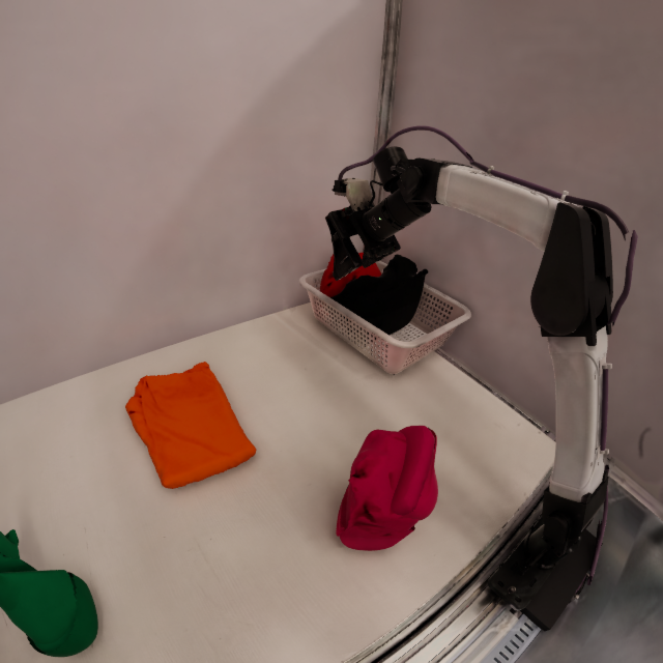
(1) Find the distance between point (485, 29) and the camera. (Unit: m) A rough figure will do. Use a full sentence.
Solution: The depth of point (485, 29) is 0.46 metres.
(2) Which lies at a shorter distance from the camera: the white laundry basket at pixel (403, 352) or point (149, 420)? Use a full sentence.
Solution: For the white laundry basket at pixel (403, 352) versus point (149, 420), closer to the camera is point (149, 420).
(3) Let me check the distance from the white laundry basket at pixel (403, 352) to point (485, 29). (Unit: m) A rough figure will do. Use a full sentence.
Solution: distance from the white laundry basket at pixel (403, 352) to point (485, 29) is roughly 0.70 metres
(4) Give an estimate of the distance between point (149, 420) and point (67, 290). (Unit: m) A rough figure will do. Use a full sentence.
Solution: The distance of point (149, 420) from point (67, 290) is about 0.32 metres.
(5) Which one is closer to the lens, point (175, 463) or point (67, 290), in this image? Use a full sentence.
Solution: Comparing point (175, 463) with point (67, 290), the nearer to the camera is point (175, 463).
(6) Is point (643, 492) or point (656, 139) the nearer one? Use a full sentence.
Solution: Between point (643, 492) and point (656, 139), the one closer to the camera is point (656, 139).
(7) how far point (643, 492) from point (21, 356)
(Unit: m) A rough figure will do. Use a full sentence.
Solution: The actual distance between point (643, 492) and point (21, 356) is close to 1.32 metres.
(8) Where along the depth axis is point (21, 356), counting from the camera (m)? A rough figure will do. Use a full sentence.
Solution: Point (21, 356) appears at a camera distance of 0.52 metres.
